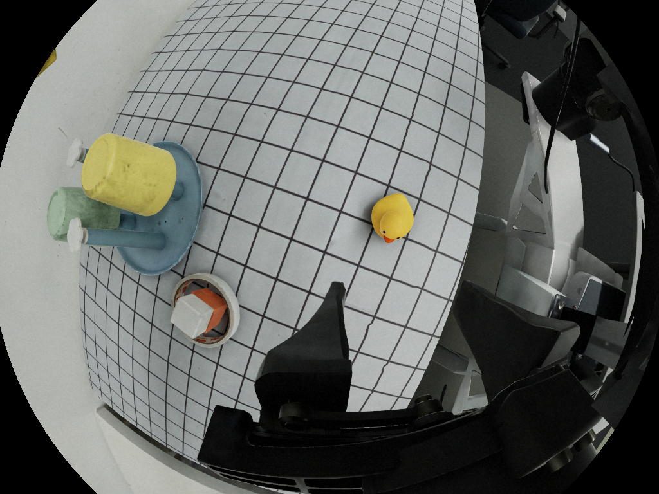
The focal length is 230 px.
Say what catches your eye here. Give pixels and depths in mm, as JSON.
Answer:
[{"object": "yellow cup", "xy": [146, 168], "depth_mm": 153}, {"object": "white tape roll", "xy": [183, 282], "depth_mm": 234}, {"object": "orange block", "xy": [213, 301], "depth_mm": 230}, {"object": "yellow toy duck", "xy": [389, 217], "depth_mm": 210}, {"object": "white block", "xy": [195, 318], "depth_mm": 192}]

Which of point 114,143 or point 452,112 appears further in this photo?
point 452,112

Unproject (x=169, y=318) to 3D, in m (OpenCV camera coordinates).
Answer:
(-0.216, 0.097, 0.254)

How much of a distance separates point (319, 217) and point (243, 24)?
1.202 ft

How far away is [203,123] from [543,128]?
45.2 centimetres

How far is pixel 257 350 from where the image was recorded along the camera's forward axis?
25.3 centimetres

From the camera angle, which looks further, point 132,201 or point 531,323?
point 132,201

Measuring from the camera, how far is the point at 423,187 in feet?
0.81

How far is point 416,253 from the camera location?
24.7 centimetres

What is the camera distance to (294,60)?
24.5cm

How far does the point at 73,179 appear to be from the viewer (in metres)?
0.21

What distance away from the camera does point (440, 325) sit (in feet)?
0.81

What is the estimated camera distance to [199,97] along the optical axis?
248 mm

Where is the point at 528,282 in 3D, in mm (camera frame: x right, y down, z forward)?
(318, 57, 276)

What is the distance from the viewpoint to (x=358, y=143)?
246mm

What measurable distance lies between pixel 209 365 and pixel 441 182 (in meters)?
0.37

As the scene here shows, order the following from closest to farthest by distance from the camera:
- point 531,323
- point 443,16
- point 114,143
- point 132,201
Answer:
point 531,323, point 114,143, point 132,201, point 443,16

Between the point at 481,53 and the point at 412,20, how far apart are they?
129 mm
